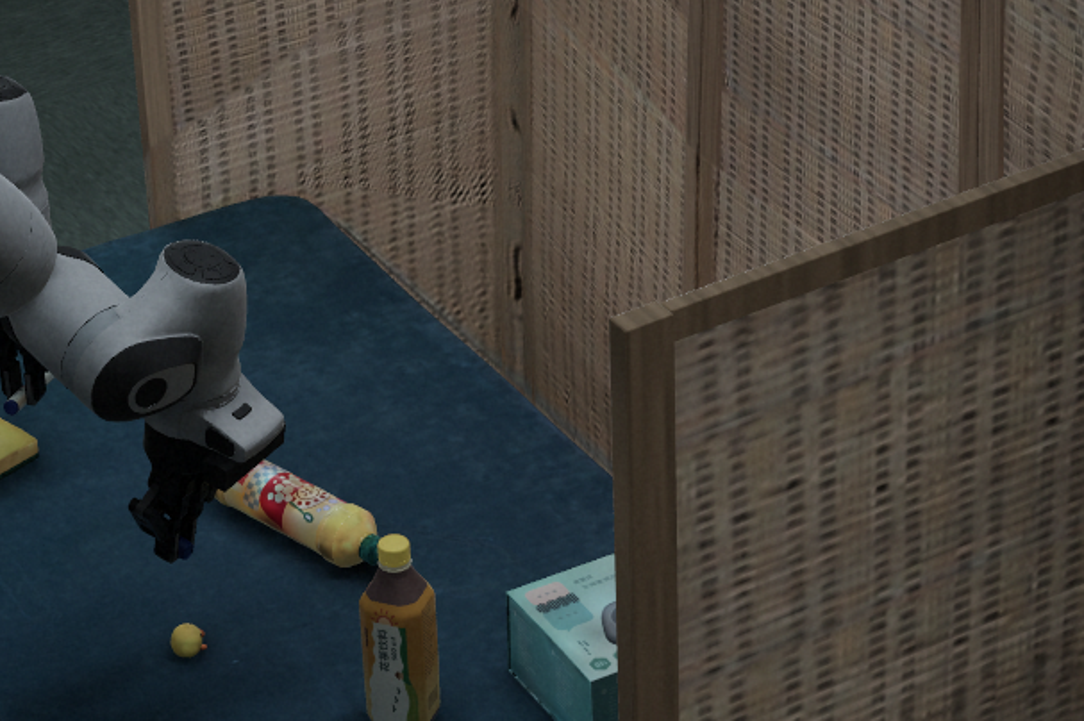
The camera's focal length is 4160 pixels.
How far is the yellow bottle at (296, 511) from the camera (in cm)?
401.7
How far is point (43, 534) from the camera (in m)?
4.138
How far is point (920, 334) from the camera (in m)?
2.743
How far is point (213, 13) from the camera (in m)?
4.545
